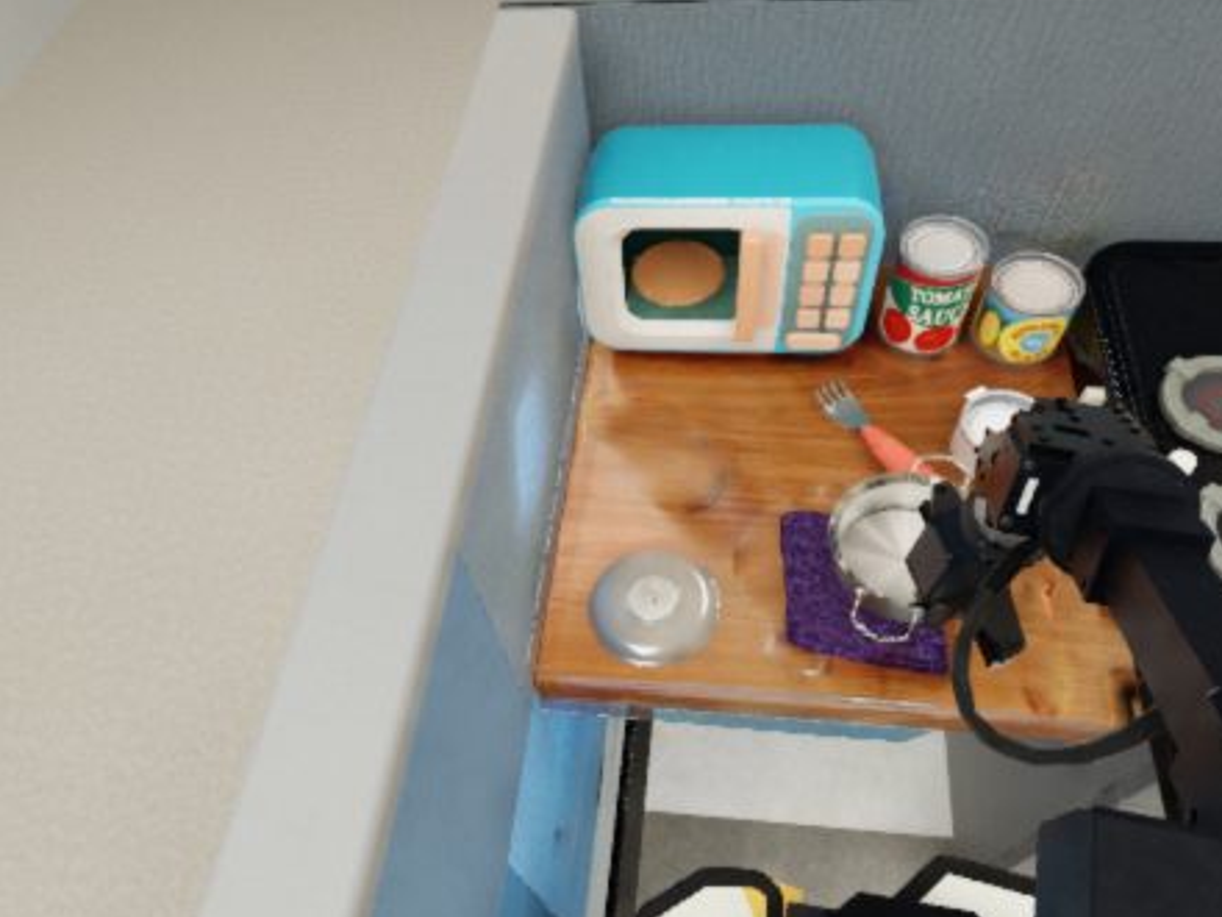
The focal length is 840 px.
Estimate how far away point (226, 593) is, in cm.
150.5
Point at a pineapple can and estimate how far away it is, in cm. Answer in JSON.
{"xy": [1017, 309], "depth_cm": 63.5}
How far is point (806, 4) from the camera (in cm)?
57.7
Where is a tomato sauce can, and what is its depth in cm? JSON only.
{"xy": [934, 279], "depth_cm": 62.5}
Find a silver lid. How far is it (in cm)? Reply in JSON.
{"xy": [629, 612], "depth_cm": 58.4}
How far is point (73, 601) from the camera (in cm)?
151.9
